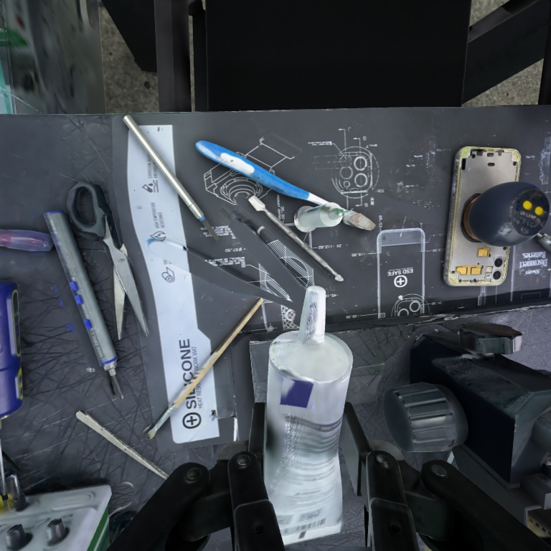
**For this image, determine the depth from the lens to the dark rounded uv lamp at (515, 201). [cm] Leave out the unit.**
26.5

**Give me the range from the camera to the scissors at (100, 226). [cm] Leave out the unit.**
27.1

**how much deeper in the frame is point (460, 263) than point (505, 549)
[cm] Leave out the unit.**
24.4

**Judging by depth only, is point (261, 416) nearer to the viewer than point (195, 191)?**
yes

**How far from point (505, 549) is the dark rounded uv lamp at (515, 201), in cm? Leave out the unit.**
28.0

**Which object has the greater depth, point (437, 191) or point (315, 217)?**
point (437, 191)

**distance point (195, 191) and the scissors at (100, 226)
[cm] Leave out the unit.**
9.4

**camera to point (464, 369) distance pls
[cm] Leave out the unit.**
23.3

